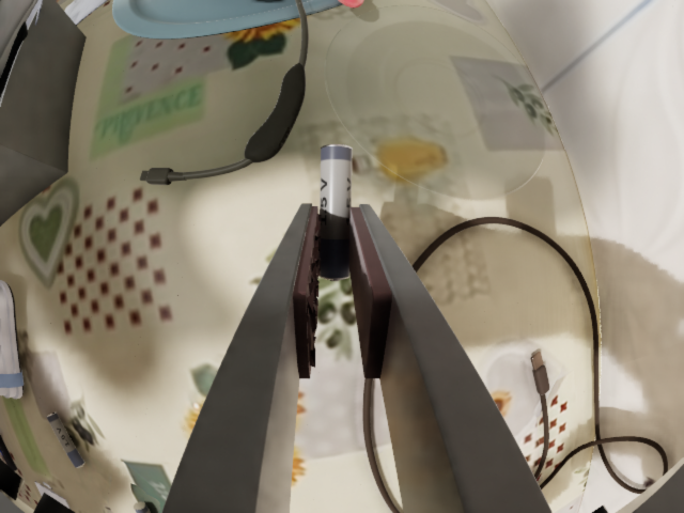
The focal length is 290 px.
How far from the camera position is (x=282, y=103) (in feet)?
0.409

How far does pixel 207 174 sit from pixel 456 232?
0.430ft

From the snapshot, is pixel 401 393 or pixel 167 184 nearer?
pixel 401 393

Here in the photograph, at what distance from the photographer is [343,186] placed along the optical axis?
8.9cm

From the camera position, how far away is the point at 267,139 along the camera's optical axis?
0.126m

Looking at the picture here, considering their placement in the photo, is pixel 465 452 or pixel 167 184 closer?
pixel 465 452

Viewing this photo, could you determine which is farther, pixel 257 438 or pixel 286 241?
pixel 286 241

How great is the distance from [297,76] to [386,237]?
10.7 centimetres

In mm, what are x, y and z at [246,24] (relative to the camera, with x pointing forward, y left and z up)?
(137, 60, 145)

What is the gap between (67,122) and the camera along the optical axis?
5.24 inches

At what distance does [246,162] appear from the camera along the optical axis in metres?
0.129

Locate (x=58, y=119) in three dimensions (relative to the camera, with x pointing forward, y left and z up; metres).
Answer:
(0.121, 0.199, 0.096)

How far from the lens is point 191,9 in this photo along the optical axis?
0.486ft

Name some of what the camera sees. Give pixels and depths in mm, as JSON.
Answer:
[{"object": "battery", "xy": [73, 450], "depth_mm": 113}, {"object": "clear dish", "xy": [426, 113], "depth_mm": 151}]

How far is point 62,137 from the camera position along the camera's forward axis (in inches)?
5.03

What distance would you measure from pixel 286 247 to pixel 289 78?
10.9 centimetres

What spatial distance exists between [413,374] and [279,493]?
0.020m

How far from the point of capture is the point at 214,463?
1.8cm
